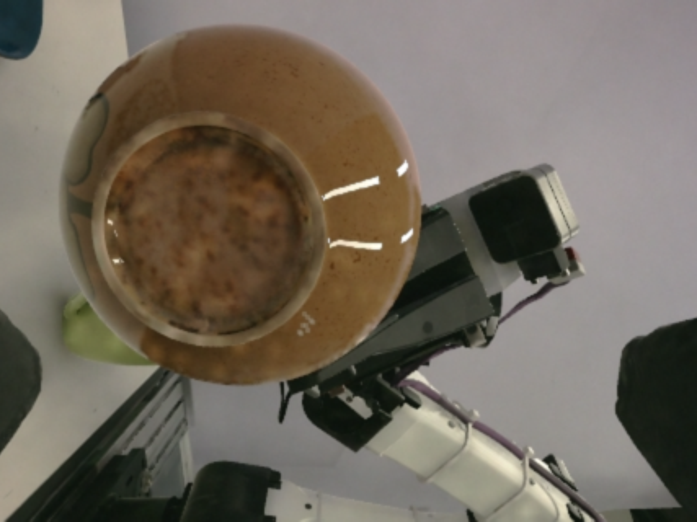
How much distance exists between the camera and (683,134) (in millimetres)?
712

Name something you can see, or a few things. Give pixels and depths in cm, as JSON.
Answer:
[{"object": "brown bowl", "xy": [216, 188], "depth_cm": 15.3}]

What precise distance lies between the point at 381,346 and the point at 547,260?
11.1 centimetres

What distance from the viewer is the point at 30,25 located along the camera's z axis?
411 millimetres

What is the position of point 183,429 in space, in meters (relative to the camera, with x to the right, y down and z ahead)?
(-0.233, 0.239, 0.778)

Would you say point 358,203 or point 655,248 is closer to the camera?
point 358,203

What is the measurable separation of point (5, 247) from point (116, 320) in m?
0.301

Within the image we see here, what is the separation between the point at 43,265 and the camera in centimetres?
45.5

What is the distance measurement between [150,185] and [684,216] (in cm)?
75.7

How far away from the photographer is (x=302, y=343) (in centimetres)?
17.0

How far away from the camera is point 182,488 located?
29.46 inches

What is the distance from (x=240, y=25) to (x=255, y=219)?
2.61 inches

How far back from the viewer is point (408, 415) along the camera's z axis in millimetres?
396

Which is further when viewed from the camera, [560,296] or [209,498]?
[560,296]

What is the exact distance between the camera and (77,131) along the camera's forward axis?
0.548ft

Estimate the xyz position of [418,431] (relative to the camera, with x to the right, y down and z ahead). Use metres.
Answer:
(0.050, 0.123, 0.405)

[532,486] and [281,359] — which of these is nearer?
[281,359]

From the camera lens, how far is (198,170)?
0.499 ft
